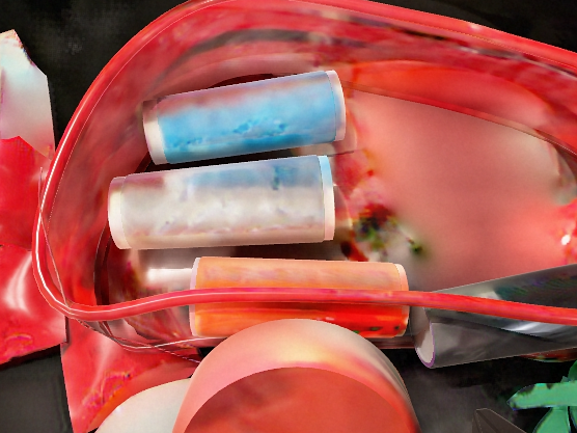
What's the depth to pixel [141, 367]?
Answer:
5.8 in from the camera.
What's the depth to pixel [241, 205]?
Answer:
5.2 in from the camera.
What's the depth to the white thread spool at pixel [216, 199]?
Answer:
5.2 in from the camera.
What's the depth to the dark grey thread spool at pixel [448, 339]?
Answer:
5.0 in from the camera.
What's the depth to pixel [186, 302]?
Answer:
4.7 in from the camera.
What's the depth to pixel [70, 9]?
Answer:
7.6 in from the camera.
